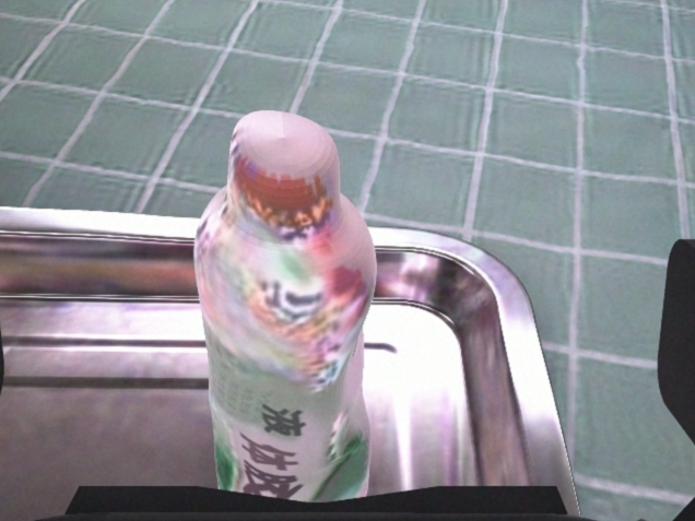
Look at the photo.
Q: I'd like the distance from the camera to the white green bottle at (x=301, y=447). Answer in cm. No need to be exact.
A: 20 centimeters from the camera.
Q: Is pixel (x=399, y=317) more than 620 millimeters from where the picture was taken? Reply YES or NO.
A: NO
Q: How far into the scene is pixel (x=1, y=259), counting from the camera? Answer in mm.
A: About 289 millimeters.
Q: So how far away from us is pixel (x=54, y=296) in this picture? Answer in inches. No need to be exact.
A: It's 12 inches away.
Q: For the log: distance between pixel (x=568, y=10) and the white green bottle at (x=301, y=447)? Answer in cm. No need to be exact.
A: Somewhere around 32 centimeters.
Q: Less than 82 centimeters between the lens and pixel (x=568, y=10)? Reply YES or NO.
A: YES
